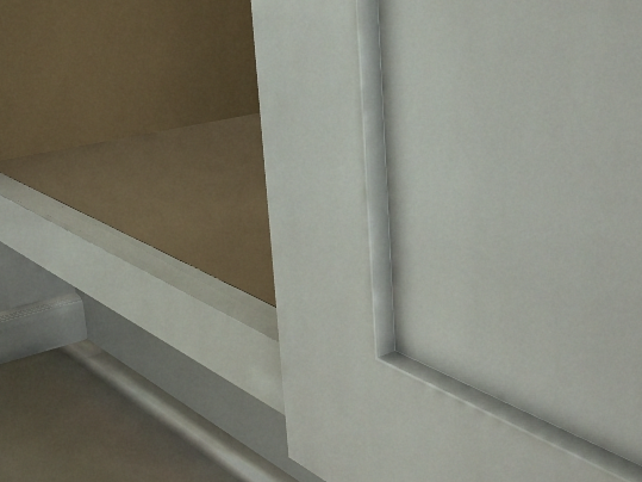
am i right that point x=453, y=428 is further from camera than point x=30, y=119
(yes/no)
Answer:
no
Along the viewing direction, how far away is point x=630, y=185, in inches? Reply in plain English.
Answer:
The depth is 9.7 inches.
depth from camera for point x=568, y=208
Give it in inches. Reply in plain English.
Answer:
The camera is 10.4 inches from point x=568, y=208.
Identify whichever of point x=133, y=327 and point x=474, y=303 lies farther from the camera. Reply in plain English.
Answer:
That would be point x=133, y=327.
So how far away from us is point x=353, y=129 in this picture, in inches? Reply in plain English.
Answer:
Looks like 12.5 inches.
